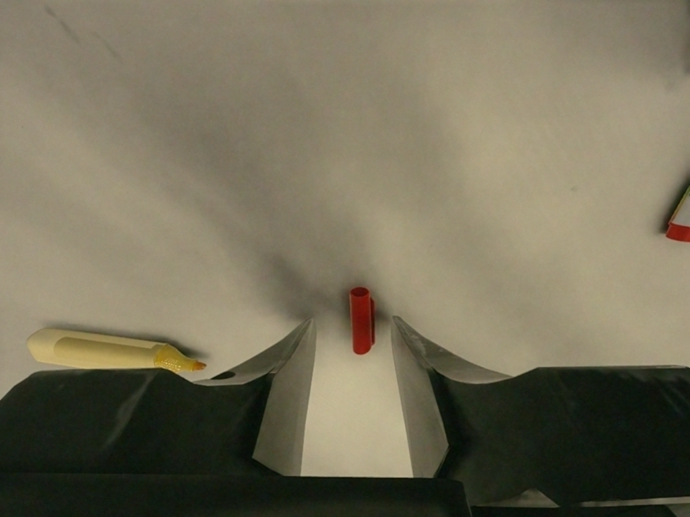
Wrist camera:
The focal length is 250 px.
From the look of it, the yellow highlighter pen at pixel 85,355 is 15 cm from the camera.
Between the surface at 163,294 and the surface at 258,141, the more distant from the lens is the surface at 163,294.
Measured in 3D, the distance from the yellow highlighter pen at pixel 85,355 to the red pen cap at pixel 365,324 is 17 cm.
